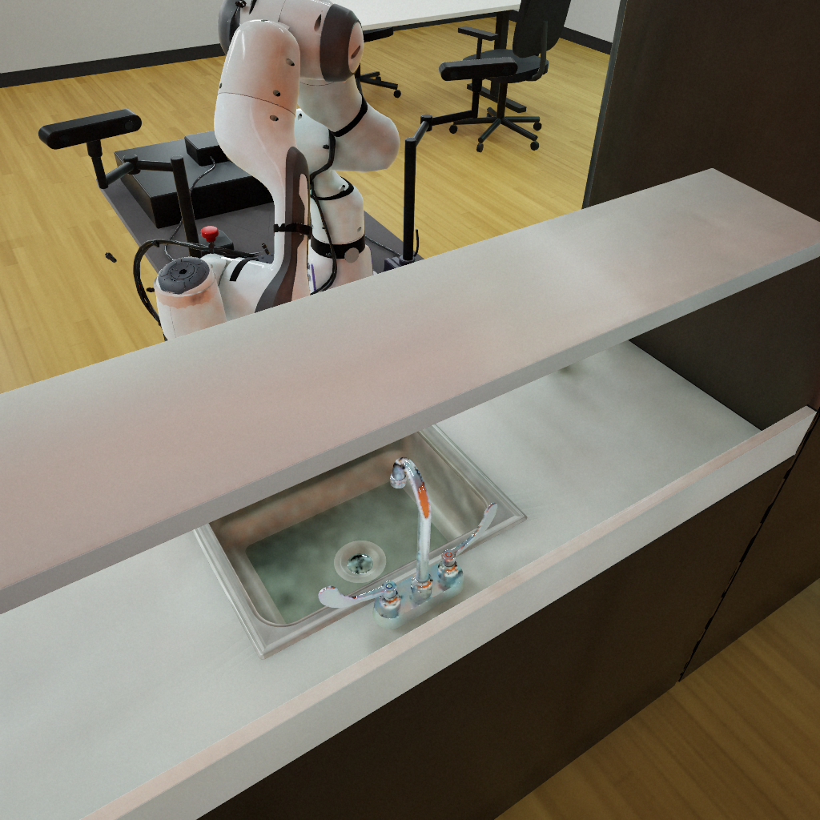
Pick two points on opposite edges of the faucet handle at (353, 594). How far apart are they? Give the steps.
True size ≈ 11.2 cm
Edges: (318, 598), (396, 591)
Size in pixels = √((396 - 318)² + (598 - 591)²) = 78 px
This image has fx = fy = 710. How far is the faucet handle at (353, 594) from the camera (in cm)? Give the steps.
Depth = focal length · true size / size in pixels = 710 · 11.2 / 78 = 101.9 cm
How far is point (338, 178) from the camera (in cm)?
145.8
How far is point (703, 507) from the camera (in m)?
1.201
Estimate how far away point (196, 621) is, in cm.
102.9
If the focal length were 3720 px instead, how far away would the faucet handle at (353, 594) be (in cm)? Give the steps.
Depth = focal length · true size / size in pixels = 3720 · 11.2 / 78 = 534.2 cm
